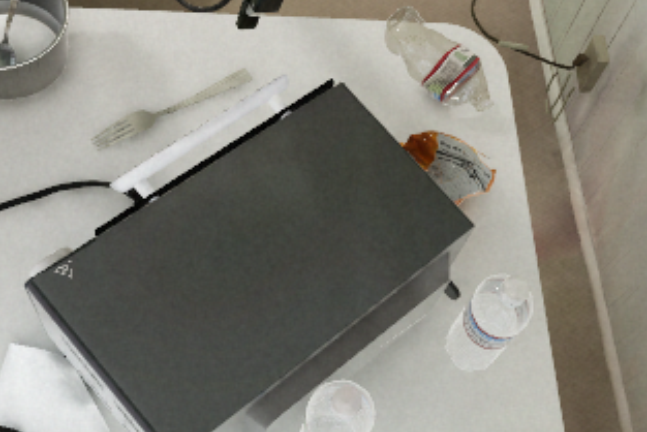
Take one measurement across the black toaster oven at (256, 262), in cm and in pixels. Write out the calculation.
True size: about 36.0 cm
Edges: (96, 392), (401, 146)
Size in the image = sqrt((401 - 96)^2 + (392 - 146)^2) = 392 px
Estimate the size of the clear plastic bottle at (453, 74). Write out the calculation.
True size: about 17.0 cm
Edges: (384, 25), (493, 103)
Size in the image = sqrt((493 - 384)^2 + (103 - 25)^2) = 134 px
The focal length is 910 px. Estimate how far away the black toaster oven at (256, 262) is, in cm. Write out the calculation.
Distance = focal length * true size / size in the image = 910 * 36.0 / 392 = 83.6 cm
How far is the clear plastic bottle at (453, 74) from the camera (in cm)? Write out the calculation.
Distance = focal length * true size / size in the image = 910 * 17.0 / 134 = 115.4 cm
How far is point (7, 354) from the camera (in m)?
0.927
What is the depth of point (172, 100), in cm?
109.6
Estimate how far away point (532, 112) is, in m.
2.118
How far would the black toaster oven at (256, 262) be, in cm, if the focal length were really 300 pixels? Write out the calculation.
Distance = focal length * true size / size in the image = 300 * 36.0 / 392 = 27.6 cm
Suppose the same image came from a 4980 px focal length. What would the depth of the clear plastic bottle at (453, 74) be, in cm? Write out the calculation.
Distance = focal length * true size / size in the image = 4980 * 17.0 / 134 = 631.8 cm
